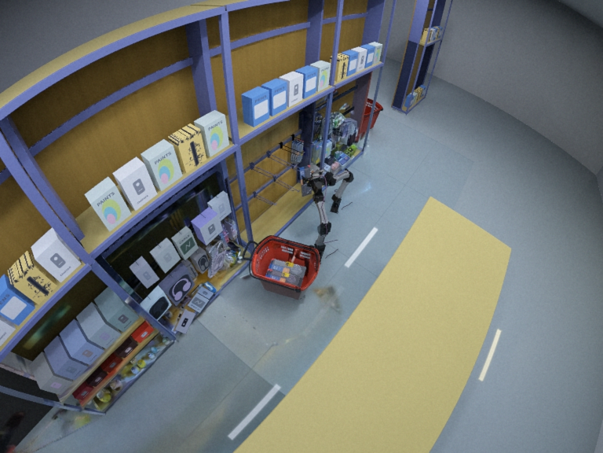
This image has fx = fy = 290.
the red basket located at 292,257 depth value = 7.6ft
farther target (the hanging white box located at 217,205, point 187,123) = The hanging white box located at 217,205
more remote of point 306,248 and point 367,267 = Point 367,267
